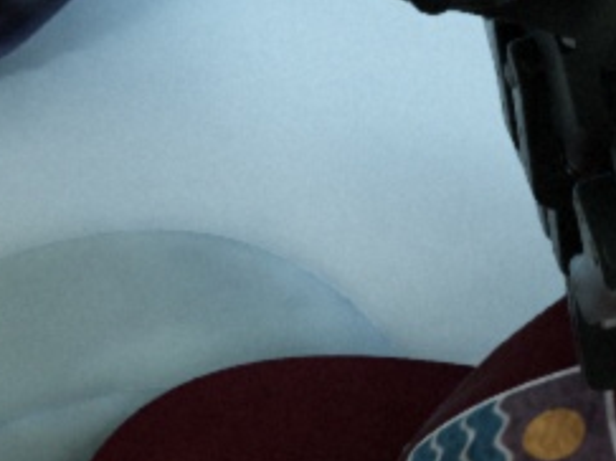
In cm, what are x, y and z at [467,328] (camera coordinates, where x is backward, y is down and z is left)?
(-107.0, 2.5, -4.1)

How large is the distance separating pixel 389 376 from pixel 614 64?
229mm

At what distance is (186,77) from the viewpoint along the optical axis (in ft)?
3.78

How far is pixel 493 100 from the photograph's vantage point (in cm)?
113.3

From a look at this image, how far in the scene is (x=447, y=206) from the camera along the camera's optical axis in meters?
1.10

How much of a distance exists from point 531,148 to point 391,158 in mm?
267

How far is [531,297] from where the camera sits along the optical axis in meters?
1.08

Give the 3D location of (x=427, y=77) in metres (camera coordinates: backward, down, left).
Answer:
(-1.142, -0.042, -0.032)

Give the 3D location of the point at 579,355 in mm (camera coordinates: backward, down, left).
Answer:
(-915, 27, -59)

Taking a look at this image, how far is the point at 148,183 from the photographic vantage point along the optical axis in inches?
44.12

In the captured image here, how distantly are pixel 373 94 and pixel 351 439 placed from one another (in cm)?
15.9

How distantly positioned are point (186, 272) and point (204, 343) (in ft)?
0.10

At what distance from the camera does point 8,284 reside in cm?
108.1

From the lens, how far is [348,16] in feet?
3.82

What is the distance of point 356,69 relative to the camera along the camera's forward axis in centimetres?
114.7

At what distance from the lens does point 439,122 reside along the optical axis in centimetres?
112.8
